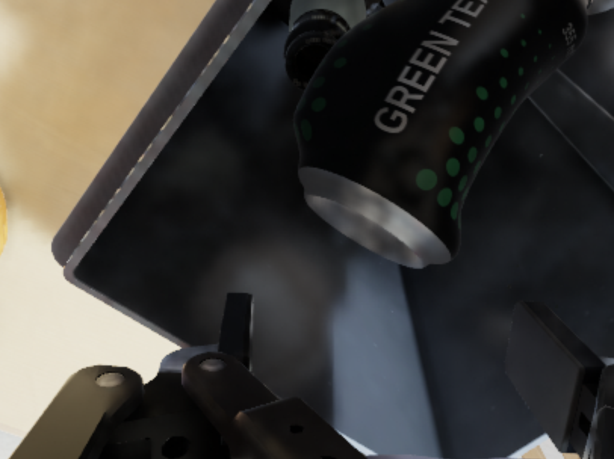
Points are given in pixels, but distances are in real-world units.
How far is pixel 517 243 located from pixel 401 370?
6.4 cm

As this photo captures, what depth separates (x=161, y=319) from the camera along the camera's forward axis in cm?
16.1

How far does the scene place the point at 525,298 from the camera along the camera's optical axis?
0.712 feet

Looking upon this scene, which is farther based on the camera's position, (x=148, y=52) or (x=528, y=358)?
(x=148, y=52)

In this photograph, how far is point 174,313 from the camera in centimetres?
16.6

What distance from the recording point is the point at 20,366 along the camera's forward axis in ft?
2.10

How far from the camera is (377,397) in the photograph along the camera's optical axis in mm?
206

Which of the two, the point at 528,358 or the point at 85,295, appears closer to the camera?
the point at 528,358

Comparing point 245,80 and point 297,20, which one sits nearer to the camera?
point 297,20

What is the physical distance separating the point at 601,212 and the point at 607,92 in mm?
59

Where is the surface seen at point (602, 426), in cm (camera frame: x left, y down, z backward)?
(-4.6, 3.1, -9.8)

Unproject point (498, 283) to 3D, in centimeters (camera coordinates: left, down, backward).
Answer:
(-7.0, 2.0, -23.2)

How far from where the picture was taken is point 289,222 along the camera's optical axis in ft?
0.82

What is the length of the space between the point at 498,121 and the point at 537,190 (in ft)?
0.17

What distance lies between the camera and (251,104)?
308mm

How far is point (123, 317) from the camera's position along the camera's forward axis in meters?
0.61

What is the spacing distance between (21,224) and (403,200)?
1.505 ft
